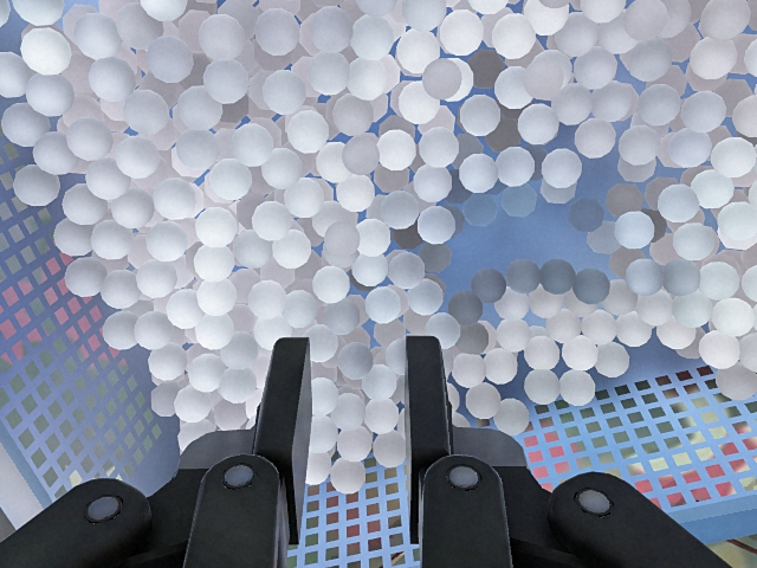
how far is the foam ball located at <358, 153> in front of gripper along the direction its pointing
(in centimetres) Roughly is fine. Roughly 4 centimeters
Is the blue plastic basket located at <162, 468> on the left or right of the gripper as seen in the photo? Left
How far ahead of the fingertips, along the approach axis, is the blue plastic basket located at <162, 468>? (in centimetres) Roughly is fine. Roughly 4 centimeters
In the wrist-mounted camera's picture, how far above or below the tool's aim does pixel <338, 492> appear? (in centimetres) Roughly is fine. Down: 7 centimeters
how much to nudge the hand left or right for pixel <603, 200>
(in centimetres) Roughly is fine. Right: 7 centimeters
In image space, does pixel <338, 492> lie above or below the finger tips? Below
